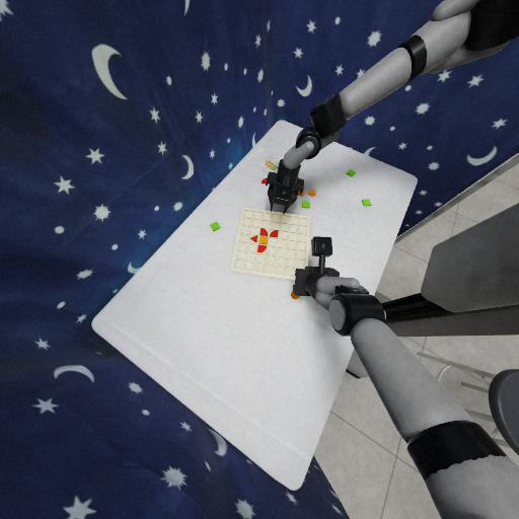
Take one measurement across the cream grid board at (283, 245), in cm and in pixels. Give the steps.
Actual size ≈ 22.0 cm
Edge pixels: (237, 239), (309, 249)
Size in pixels = √((309 - 237)² + (249 - 239)²) = 73 px
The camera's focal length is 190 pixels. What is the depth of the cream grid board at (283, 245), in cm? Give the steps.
Depth = focal length · actual size / size in pixels = 190 · 22.0 / 73 = 57.3 cm
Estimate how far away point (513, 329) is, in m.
0.438
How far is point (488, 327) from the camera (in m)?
0.477
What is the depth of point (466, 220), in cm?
159.0
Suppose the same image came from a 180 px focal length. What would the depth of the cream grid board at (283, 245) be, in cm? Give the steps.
Depth = focal length · actual size / size in pixels = 180 · 22.0 / 73 = 54.2 cm
